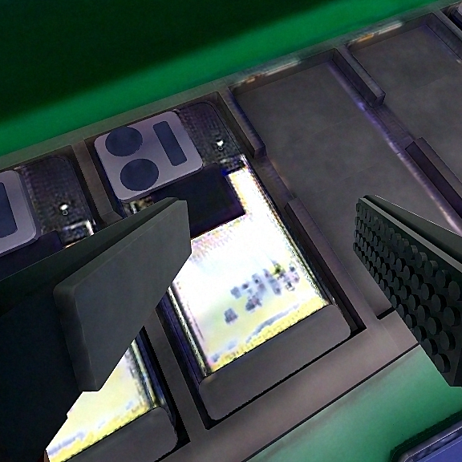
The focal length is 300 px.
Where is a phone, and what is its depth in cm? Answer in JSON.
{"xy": [232, 302], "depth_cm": 14.6}
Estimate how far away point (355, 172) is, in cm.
18.7
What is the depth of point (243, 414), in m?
0.13
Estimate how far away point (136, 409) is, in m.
0.13
